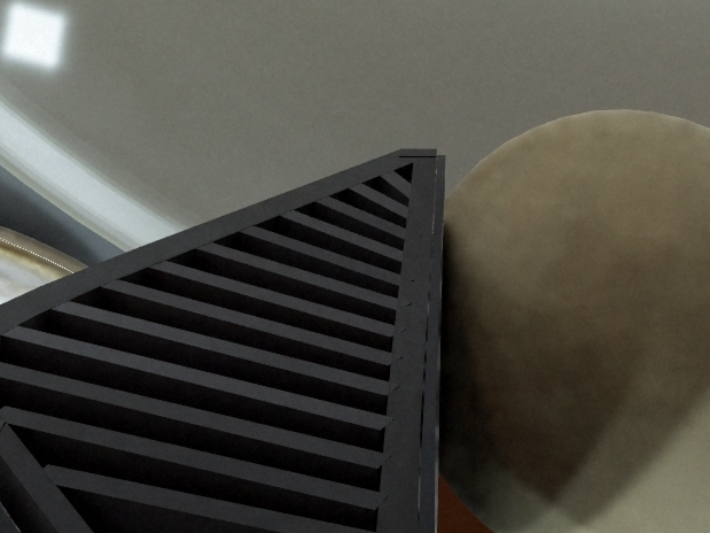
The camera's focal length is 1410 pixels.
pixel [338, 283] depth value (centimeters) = 7.2
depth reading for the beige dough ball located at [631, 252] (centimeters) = 7.4
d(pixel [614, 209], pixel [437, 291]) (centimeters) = 1.1
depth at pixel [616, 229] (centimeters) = 7.4
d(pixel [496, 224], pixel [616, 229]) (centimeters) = 0.7
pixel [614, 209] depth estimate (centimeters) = 7.5
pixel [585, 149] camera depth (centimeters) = 7.8
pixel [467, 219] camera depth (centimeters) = 8.0
